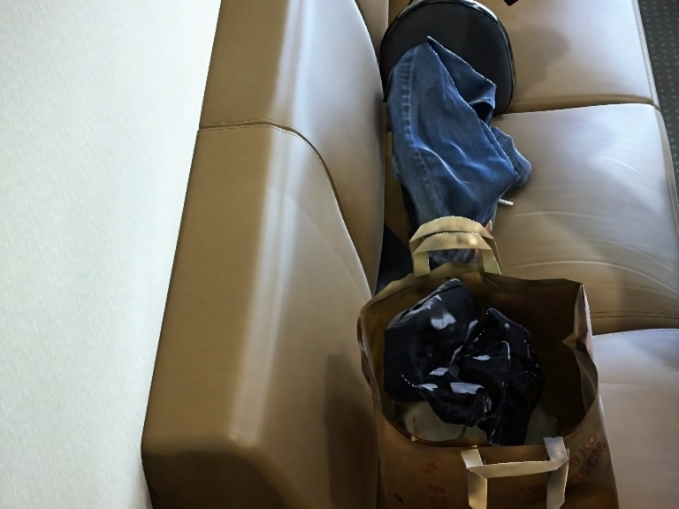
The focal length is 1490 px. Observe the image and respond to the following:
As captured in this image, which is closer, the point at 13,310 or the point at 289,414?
the point at 13,310

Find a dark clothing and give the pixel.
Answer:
[495, 360]

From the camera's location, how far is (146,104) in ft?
5.669

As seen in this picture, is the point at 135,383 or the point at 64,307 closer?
the point at 64,307

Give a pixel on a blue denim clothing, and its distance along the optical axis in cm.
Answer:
(421, 111), 241.1 cm

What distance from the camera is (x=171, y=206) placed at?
1879mm

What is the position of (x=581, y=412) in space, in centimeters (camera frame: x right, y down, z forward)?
(32.7, 21.3, 201.8)

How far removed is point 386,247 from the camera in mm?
2476

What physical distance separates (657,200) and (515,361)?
79.6 centimetres

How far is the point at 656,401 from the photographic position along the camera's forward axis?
2171mm

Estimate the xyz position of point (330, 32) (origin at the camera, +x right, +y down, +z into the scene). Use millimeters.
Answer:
(-15, -354, 2378)

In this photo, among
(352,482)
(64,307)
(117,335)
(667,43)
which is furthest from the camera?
(667,43)

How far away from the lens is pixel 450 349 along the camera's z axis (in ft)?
5.757

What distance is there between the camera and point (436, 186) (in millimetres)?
2348

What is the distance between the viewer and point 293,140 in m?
2.067

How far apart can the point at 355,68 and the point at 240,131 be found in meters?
0.416

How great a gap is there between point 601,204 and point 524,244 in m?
0.159

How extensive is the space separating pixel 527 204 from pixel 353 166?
0.385 meters

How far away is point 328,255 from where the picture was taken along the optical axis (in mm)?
2002
